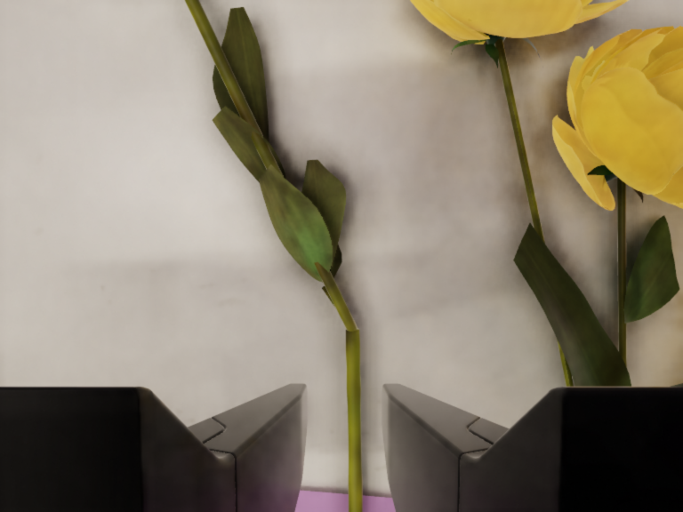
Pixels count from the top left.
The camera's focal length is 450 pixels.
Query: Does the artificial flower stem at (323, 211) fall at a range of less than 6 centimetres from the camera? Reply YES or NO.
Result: NO.
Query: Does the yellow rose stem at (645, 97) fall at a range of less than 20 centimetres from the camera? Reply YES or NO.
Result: YES.
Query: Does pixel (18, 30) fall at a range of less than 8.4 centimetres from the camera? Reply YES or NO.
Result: NO.
